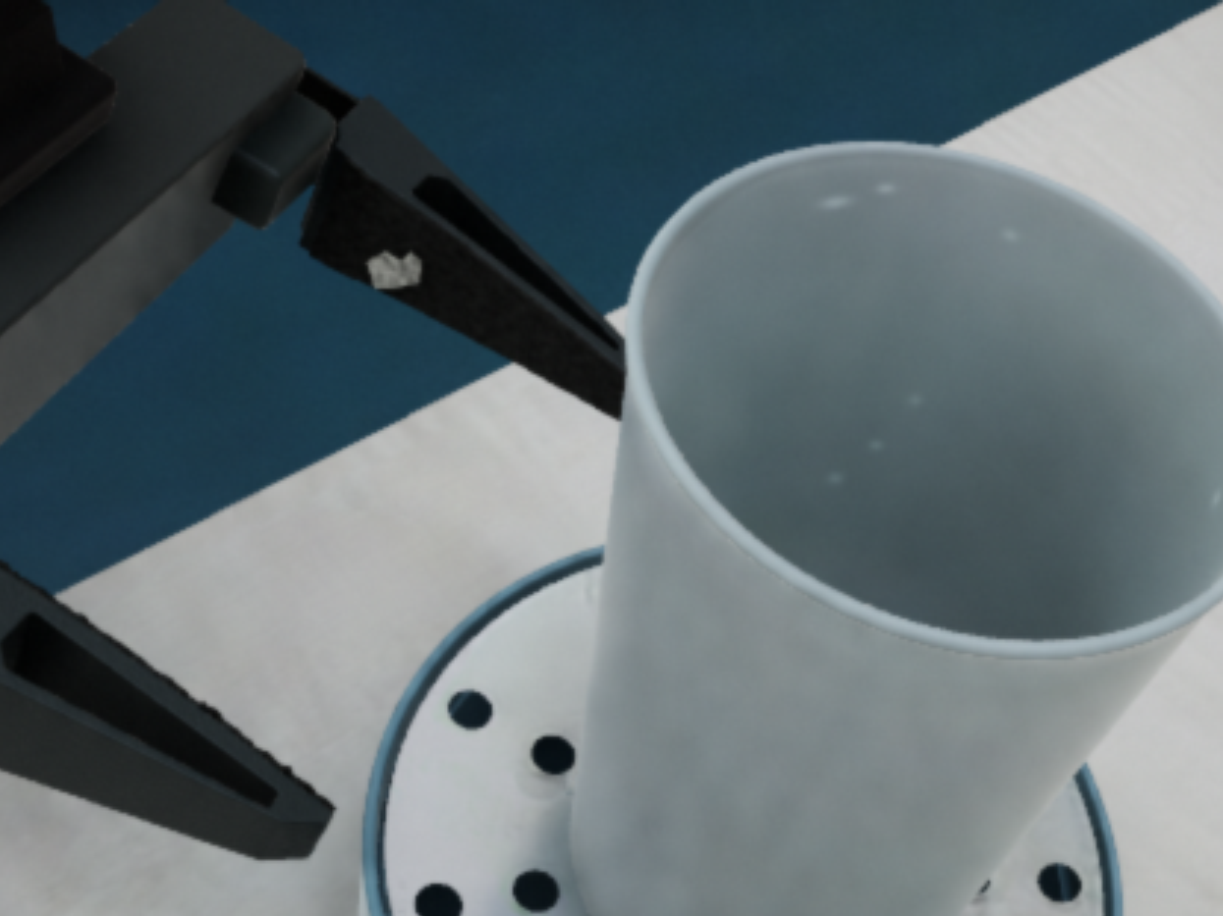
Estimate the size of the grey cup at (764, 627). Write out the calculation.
Physical size ~ 11.5 cm
Edges: (572, 856), (1114, 212)
Size in the image = sqrt((1114 - 572)**2 + (856 - 212)**2) = 842 px
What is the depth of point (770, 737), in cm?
20.3
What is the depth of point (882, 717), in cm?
19.3
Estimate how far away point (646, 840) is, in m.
0.238
